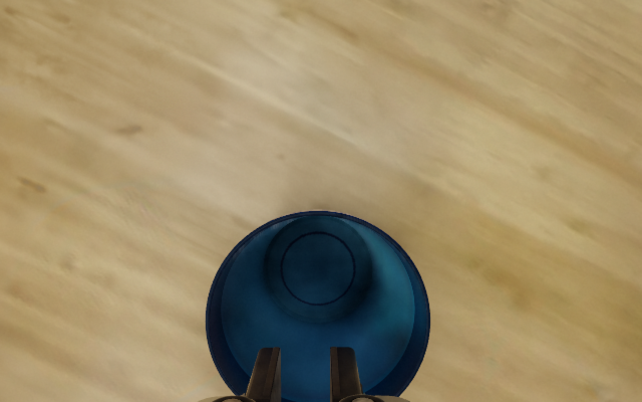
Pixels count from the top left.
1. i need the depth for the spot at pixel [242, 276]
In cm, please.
approximately 23.0 centimeters
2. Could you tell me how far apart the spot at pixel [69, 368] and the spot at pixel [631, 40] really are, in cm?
approximately 31.1 centimeters
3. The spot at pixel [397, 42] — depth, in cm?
approximately 26.4 centimeters
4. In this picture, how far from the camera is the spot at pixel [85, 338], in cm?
approximately 27.8 centimeters
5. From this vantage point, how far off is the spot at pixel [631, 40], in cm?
approximately 26.4 centimeters
